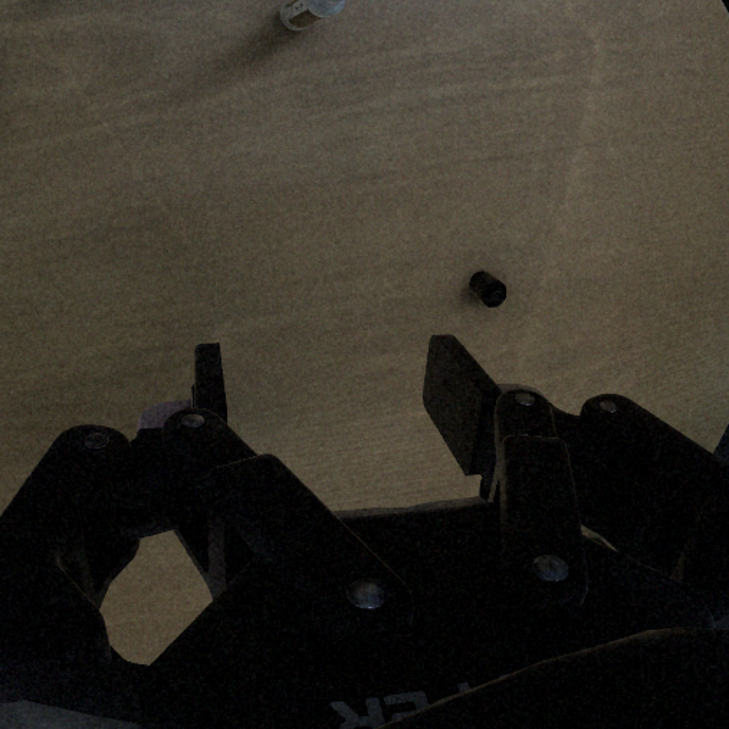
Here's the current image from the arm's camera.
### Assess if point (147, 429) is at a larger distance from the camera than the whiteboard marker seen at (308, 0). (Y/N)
N

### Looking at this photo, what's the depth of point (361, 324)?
41.0 cm

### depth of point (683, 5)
37.0 cm

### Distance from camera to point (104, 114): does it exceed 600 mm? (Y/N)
N

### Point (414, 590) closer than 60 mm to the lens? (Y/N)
N

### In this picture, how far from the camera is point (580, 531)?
9.2 cm

